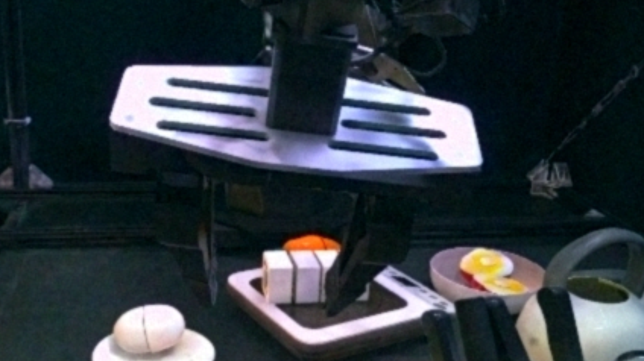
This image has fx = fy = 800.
(1) Estimate the true distance between the toy knife near (441, 345) and the black knife handle near (567, 348). I need it in inches. Just the number.
Solution: 2.5
(2) Quick one: depth of the toy knife near (441, 345) (inches)? Just the number.
Solution: 16.7
(3) What's the distance from my viewpoint to the surface at (82, 231) (inches)? Just the number.
Solution: 35.0
(4) If I'm looking through this camera, how far away is the black knife handle near (567, 348) (inches)? Just the number.
Solution: 16.3
(5) Tell me if the surface at (474, 229) is beyond 93 inches from the camera.
Solution: No.
